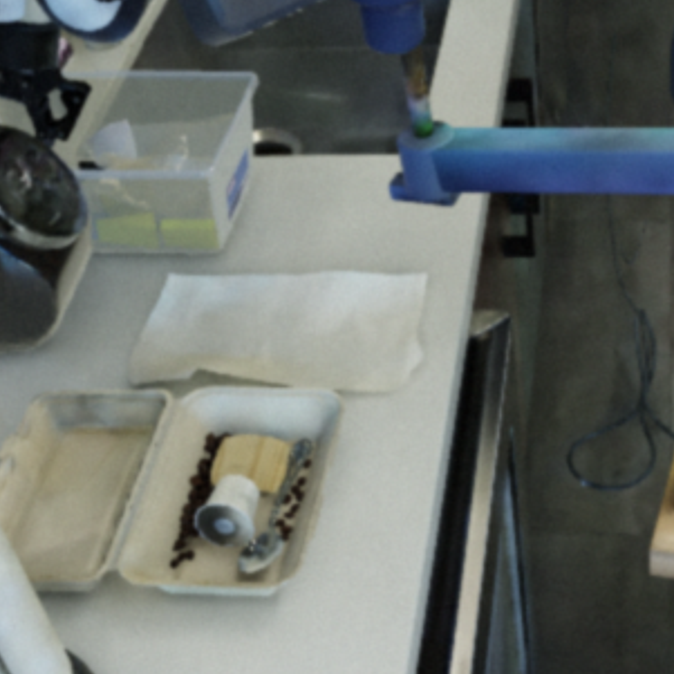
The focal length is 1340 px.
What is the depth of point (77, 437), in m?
1.24
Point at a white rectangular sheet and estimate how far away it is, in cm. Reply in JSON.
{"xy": [227, 321], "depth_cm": 135.7}
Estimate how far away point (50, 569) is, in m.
1.14
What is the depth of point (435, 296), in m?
1.37
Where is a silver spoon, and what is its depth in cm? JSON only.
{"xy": [263, 556], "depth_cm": 113.4}
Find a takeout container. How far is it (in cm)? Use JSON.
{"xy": [52, 489], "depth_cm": 120.2}
